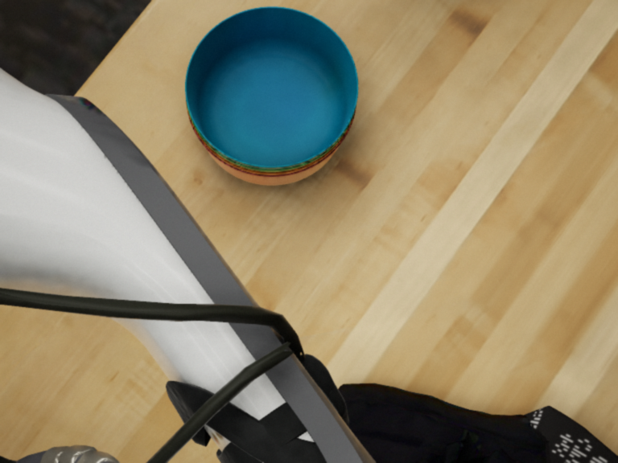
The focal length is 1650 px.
how far away is pixel (x=438, y=134) from the camera in this shot
(in cm) No need to be exact.
=> It's about 118 cm away.
Estimate the distance from the camera to the blue plastic bowl at (x=238, y=100). (in cm) No need to be exact.
=> Around 116 cm.
Which one is deeper in the image, pixel (x=182, y=305) or pixel (x=562, y=339)?
=> My answer is pixel (x=562, y=339).
distance from camera to pixel (x=467, y=73)? (in cm) No need to be exact.
=> Approximately 119 cm.
Checking: how far is pixel (x=413, y=343) from my camera right now? (in cm) No need to be exact.
=> 113 cm from the camera.
Depth reading at pixel (x=438, y=90)? (in cm) No need to be exact.
=> Around 119 cm.
